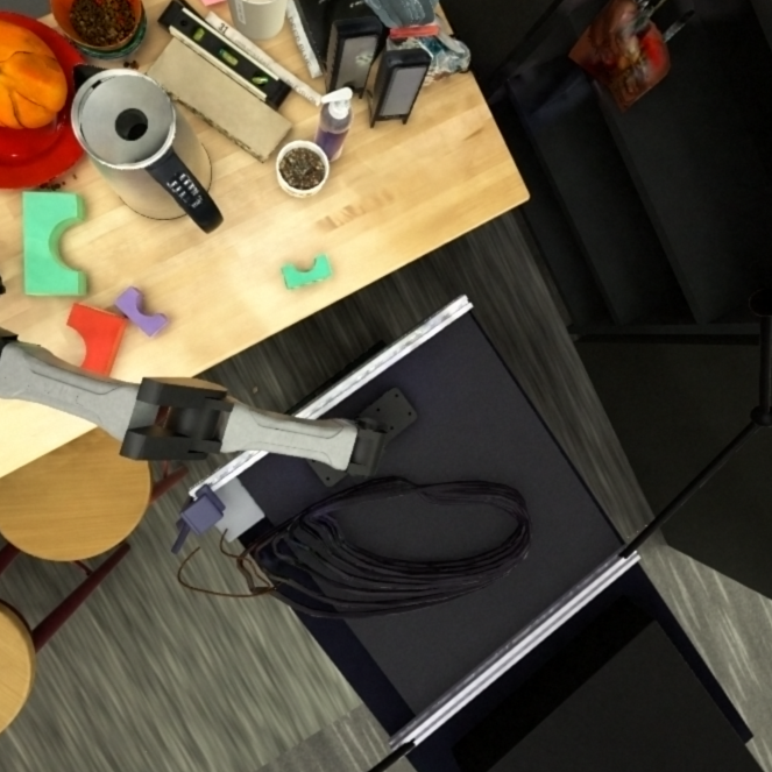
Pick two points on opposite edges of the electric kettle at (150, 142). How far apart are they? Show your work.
Physical size ≈ 12.8 cm
Endpoints: (104, 178), (185, 117)
Size in pixels = sqrt((185 - 104)^2 + (178 - 117)^2) = 101 px
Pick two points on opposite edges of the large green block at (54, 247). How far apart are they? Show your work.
Physical size ≈ 15.3 cm
Endpoints: (53, 192), (55, 295)
Size in pixels = sqrt((55 - 53)^2 + (295 - 192)^2) = 103 px
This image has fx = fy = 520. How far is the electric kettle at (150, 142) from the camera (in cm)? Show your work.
Distance from the camera = focal length * physical size / size in pixels = 520 * 12.8 / 101 = 65.9 cm
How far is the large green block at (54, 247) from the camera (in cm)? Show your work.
Distance from the camera = focal length * physical size / size in pixels = 520 * 15.3 / 103 = 77.2 cm
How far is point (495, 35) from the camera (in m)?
1.574
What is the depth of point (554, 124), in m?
1.645
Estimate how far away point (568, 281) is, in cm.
190.9
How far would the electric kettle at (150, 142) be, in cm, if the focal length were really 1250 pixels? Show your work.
Distance from the camera = focal length * physical size / size in pixels = 1250 * 12.8 / 101 = 158.4 cm
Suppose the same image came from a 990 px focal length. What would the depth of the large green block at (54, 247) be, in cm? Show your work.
Distance from the camera = focal length * physical size / size in pixels = 990 * 15.3 / 103 = 147.1 cm
